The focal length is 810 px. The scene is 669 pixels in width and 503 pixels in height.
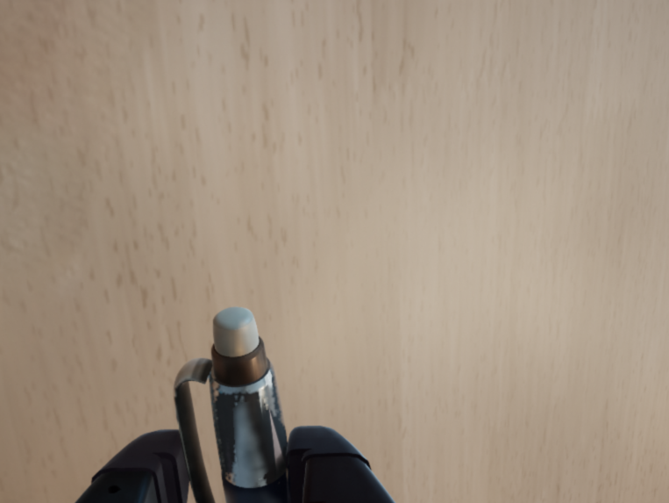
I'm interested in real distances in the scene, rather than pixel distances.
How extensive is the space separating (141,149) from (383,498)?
0.149 meters

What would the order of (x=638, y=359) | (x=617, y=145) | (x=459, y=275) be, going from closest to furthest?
(x=459, y=275) < (x=617, y=145) < (x=638, y=359)

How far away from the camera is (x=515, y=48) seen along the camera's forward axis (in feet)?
0.933

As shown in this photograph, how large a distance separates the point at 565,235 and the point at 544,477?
11.8 centimetres

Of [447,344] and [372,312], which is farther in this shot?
[447,344]

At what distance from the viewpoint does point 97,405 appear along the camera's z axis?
0.244m

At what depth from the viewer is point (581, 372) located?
361 millimetres

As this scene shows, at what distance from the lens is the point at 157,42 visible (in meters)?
0.220

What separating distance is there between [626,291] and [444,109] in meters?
0.141

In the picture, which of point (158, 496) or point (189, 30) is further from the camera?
point (189, 30)

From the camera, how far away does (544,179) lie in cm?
31.2

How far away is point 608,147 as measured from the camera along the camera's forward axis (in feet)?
1.064

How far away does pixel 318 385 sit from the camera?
285 mm

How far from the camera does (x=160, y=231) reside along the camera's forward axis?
0.237 meters

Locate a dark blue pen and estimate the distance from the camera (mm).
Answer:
(245, 463), 113 mm

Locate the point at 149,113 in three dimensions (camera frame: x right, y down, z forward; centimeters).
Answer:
(-5.2, -3.8, 22.4)

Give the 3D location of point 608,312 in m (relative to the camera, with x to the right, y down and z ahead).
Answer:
(0.121, 0.027, 0.357)

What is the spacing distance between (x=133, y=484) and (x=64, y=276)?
0.131 metres
